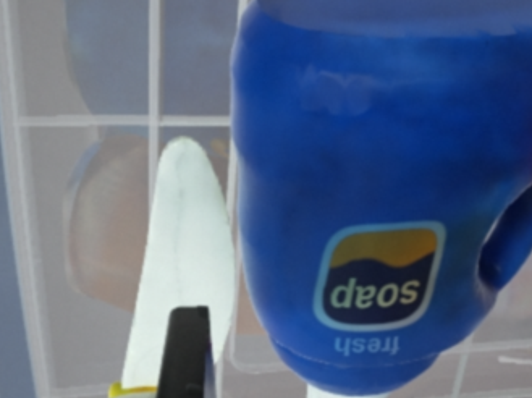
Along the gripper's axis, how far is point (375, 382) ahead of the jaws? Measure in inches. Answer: 0.8 inches ahead.
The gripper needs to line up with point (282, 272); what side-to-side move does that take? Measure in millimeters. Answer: Something like 24 millimeters left.
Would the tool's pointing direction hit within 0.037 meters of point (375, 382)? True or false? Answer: true
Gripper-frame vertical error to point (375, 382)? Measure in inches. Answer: It's 0.9 inches down.
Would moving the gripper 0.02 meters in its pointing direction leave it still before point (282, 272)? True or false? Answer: false
